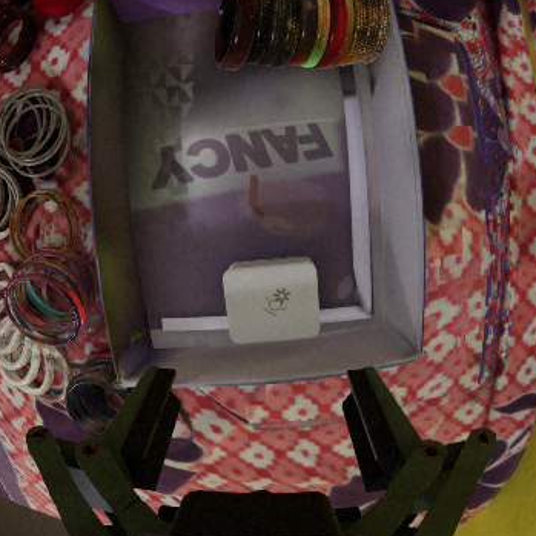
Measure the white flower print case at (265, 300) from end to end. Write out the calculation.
Real size ~ 6.3 cm
Edges: (226, 304), (317, 295)
Size in the image = sqrt((317 - 226)**2 + (304 - 295)**2) = 91 px
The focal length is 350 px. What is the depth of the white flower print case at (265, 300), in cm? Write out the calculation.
Distance from the camera = focal length * real size / size in the image = 350 * 6.3 / 91 = 24.2 cm
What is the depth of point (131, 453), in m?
0.086
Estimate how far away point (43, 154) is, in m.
0.250
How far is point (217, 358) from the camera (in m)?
0.239
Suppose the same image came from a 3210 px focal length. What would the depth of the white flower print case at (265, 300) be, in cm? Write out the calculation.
Distance from the camera = focal length * real size / size in the image = 3210 * 6.3 / 91 = 222.2 cm
